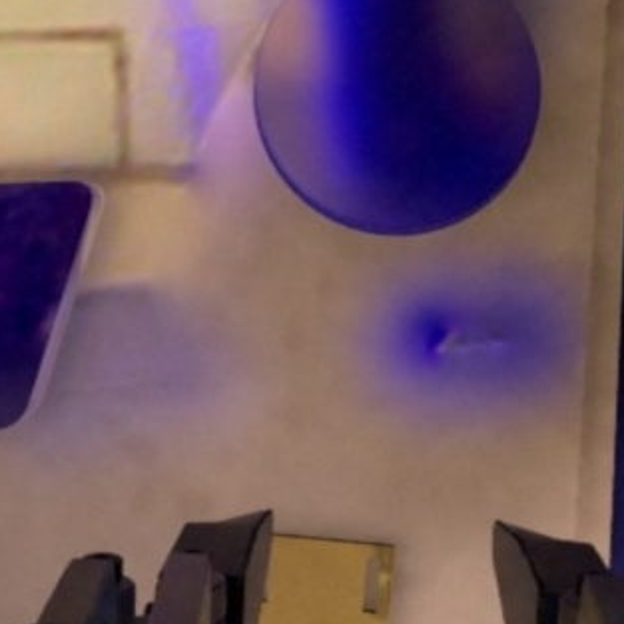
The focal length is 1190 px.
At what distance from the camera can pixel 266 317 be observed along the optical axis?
28.3cm

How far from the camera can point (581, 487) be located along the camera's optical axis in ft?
0.94

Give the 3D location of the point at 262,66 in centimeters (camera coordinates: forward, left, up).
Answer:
(24.4, 1.0, 5.0)

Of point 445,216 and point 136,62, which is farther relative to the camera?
point 136,62

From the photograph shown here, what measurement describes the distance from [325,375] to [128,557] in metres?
0.07

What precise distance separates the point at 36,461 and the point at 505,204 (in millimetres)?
128

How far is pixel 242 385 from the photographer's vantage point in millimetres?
285

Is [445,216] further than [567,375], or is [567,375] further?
[567,375]

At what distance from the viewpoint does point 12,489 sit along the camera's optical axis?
0.947 feet

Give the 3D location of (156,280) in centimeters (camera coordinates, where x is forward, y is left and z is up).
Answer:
(28.4, 3.7, 0.8)

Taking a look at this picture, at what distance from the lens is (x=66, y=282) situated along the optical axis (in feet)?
0.89

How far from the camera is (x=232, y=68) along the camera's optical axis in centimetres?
28.0

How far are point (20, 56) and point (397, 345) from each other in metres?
0.11

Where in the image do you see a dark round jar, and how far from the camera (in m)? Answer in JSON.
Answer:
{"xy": [353, 96], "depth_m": 0.244}

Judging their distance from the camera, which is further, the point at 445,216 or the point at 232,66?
the point at 232,66

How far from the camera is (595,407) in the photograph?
28.6 cm

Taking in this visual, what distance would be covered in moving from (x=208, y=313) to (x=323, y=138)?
0.197ft

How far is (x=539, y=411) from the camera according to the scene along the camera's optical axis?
0.28m
